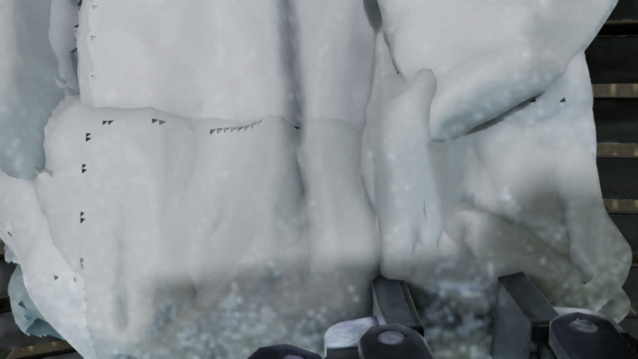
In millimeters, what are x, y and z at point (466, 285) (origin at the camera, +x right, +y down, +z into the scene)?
(33, 23, 153)

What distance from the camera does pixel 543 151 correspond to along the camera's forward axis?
6.86 inches

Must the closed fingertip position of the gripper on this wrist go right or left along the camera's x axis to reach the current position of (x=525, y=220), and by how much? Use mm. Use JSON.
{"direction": "right", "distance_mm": 21}

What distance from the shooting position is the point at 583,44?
6.74 inches

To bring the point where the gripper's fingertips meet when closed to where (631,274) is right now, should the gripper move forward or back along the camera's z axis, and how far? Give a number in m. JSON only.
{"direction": "forward", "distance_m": 0.138}

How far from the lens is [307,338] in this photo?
15.6cm

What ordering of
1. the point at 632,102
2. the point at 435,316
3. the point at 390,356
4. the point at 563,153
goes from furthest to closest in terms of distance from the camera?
the point at 632,102
the point at 563,153
the point at 435,316
the point at 390,356

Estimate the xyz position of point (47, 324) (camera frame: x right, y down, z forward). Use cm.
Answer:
(-9.3, 5.0, 23.9)

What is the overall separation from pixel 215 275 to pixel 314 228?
25mm

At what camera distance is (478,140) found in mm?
166

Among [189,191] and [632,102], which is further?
[632,102]

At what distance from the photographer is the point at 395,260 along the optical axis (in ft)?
0.497

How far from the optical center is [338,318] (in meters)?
0.152

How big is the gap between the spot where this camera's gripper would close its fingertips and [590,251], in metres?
0.040

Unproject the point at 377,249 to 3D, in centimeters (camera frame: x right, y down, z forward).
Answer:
(1.3, 1.6, 15.6)

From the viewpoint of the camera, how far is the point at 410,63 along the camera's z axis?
150 millimetres

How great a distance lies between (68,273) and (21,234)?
2.0 cm

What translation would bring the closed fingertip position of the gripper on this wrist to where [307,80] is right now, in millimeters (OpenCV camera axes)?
(-32, -53, 4)

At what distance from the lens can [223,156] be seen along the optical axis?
0.566ft

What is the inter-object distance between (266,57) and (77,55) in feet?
0.170

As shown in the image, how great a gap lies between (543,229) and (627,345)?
5.4 centimetres

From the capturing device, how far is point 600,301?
0.568 ft

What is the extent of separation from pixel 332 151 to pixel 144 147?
0.148 ft

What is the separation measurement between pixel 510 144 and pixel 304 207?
53mm

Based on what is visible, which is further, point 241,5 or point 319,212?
point 241,5

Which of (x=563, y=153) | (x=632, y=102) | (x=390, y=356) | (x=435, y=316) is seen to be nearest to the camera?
(x=390, y=356)
